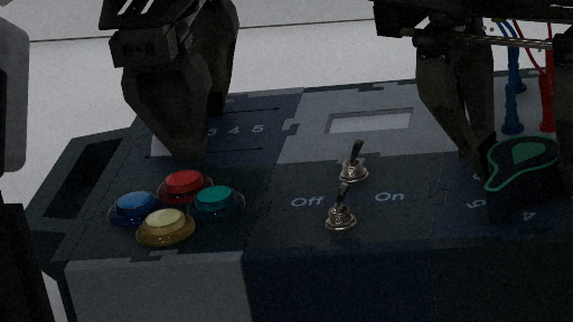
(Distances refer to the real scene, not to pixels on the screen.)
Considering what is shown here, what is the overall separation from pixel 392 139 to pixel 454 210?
0.103 m

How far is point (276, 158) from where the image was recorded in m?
0.893

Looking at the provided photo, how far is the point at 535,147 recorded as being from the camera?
80.3 cm

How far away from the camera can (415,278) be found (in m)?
0.777

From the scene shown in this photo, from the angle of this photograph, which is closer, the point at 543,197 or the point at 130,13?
the point at 543,197

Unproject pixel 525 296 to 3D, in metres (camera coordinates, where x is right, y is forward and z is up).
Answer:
(0.123, 0.771, -0.070)

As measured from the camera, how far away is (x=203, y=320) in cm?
81.2

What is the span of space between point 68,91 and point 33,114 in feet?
0.152

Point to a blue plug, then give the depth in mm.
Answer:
[512, 102], 865 mm

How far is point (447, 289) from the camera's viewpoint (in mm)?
777

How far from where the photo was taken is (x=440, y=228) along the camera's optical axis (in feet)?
2.575

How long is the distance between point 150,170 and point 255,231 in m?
0.118

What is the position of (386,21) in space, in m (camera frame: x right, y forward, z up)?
(0.053, 0.791, 0.074)

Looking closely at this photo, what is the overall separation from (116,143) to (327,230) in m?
0.209

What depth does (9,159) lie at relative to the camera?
412 millimetres

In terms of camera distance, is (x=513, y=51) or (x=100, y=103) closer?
(x=513, y=51)

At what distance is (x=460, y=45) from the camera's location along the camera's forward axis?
0.786 metres

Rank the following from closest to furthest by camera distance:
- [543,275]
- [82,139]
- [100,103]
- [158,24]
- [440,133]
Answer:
[543,275]
[158,24]
[440,133]
[82,139]
[100,103]
